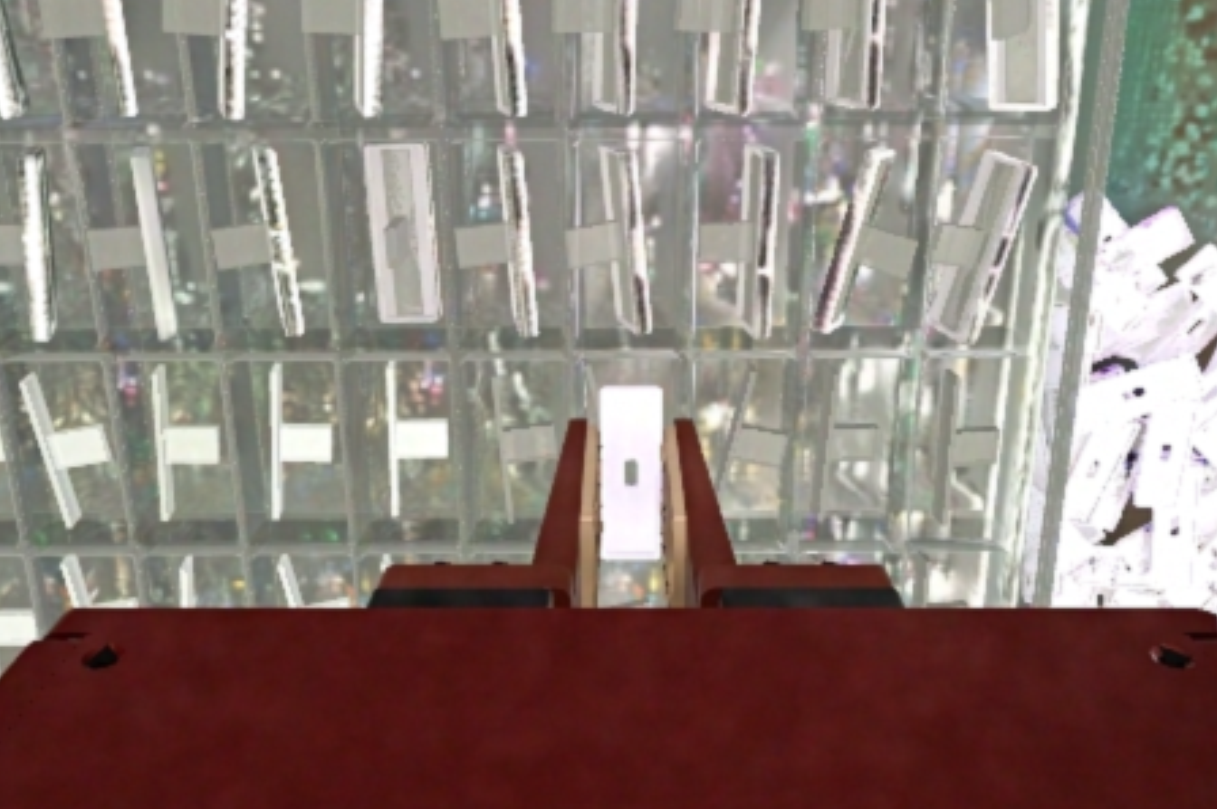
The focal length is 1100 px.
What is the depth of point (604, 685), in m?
0.12
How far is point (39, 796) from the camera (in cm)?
10.4
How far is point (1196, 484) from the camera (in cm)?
32.0
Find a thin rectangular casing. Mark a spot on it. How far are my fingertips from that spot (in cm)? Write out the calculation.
Where the fingertips would meet: at (631, 475), depth: about 21.8 cm
Thin rectangular casing: at (995, 210), depth: about 20.7 cm
Forward = object depth - fingertip depth = 20.7 - 21.8 = -1.1 cm
Right of the fingertips: about 6.8 cm
Down from the fingertips: about -5.2 cm
Total distance = sqrt(forward^2 + right^2 + down^2) = sqrt((-1.1)^2 + 6.8^2 + (-5.2)^2) = 8.6 cm
